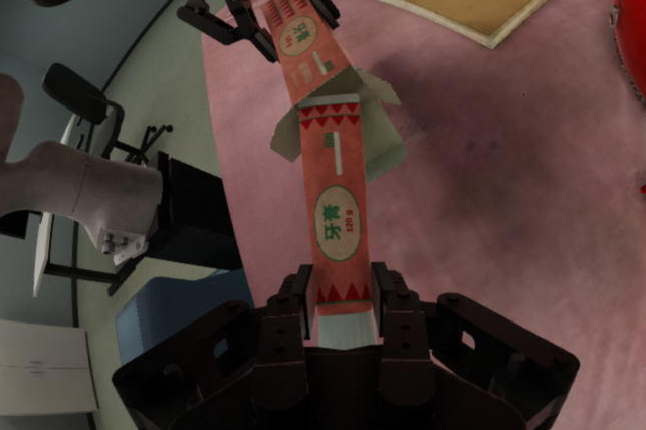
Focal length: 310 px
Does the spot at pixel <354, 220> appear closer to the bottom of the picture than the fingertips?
no
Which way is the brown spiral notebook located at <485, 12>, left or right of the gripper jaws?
right
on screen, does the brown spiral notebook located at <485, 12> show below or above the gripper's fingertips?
above
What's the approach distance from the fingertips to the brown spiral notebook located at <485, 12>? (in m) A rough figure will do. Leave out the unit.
0.15
